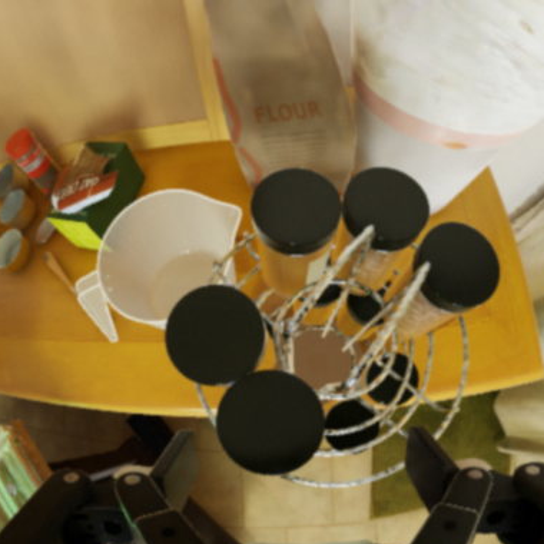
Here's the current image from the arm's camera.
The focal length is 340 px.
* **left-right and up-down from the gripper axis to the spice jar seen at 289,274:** left 1 cm, up 7 cm
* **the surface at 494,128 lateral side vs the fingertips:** right
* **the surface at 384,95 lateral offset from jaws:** right 8 cm
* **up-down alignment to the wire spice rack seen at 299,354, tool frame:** down 2 cm
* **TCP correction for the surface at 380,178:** right 4 cm, up 12 cm
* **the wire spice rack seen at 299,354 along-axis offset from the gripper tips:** 22 cm
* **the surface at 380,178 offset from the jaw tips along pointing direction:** 3 cm
